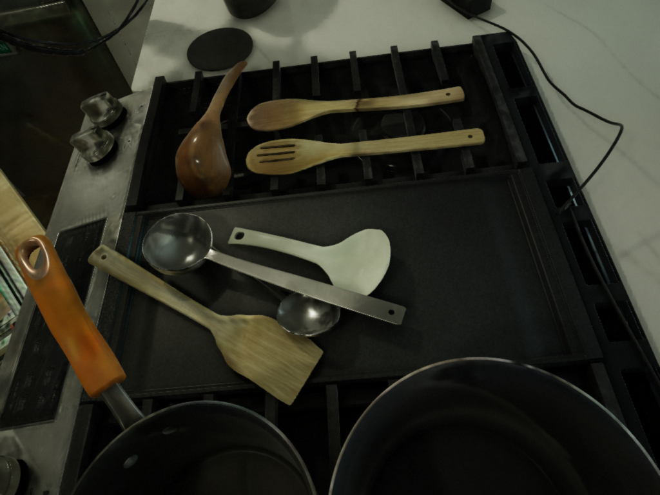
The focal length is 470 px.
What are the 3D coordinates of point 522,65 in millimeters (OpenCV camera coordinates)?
(272, -257, 662)

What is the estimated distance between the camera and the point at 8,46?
123.6 cm

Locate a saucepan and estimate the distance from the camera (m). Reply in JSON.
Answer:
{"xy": [195, 460], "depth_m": 0.408}

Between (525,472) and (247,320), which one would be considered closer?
(525,472)

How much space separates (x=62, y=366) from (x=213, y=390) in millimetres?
186

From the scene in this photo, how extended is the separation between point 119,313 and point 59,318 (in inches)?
6.90

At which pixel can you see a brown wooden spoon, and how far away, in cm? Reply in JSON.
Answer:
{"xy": [203, 174], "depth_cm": 56.1}

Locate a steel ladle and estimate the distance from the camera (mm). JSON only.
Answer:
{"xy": [182, 232], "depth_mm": 542}

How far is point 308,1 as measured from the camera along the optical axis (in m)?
0.842

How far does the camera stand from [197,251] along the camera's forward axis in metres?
0.539

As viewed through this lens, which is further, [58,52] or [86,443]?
[58,52]

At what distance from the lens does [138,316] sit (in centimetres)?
51.0

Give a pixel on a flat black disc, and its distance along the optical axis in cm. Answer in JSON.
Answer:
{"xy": [211, 49], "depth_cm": 78.3}

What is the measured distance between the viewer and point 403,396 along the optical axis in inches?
12.36

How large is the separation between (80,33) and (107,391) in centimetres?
120.9

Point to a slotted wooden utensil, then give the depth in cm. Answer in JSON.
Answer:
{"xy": [316, 151], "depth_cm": 59.4}

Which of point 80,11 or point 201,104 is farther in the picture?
point 80,11

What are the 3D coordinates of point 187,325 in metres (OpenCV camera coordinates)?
(-0.150, 0.082, 0.494)

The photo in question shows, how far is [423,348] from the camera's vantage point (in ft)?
1.484

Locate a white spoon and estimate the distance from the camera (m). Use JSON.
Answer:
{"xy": [367, 263], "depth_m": 0.502}

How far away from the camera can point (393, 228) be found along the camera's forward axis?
0.530 m

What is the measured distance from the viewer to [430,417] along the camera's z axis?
378 mm

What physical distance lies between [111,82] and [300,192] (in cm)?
104.4
